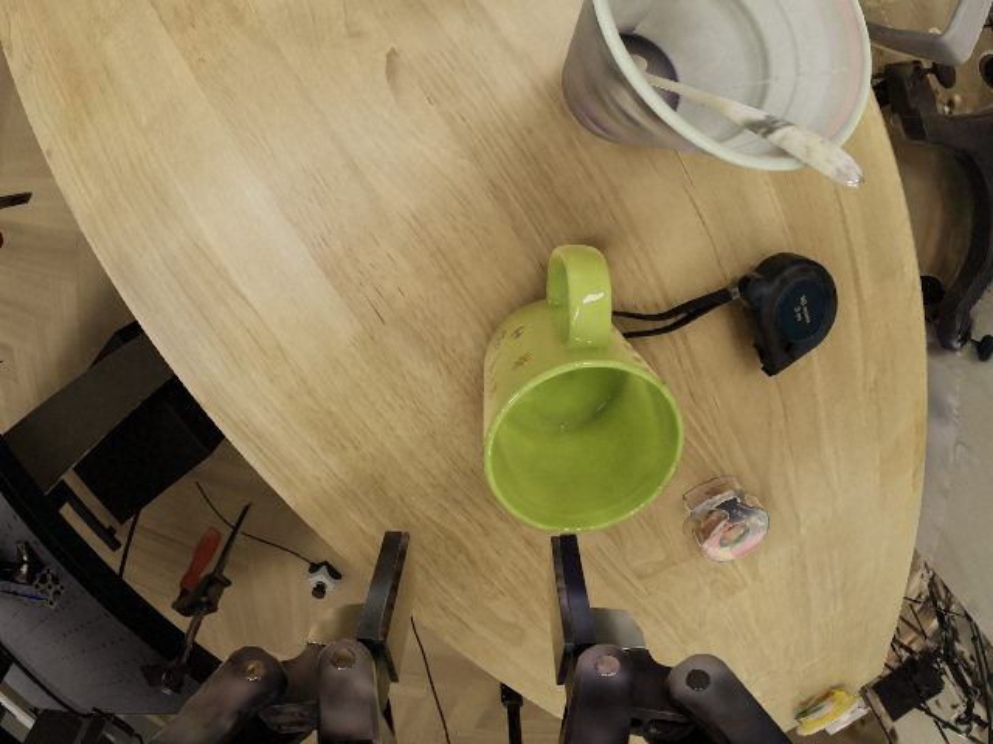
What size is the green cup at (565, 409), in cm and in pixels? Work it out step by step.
Real span ≈ 11.8 cm
Endpoints: (516, 311), (621, 520)
Apparent span = √((621 - 516)² + (520 - 311)²) = 234 px
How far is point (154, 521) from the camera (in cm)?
119.1
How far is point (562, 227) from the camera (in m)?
0.24
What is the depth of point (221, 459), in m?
1.09
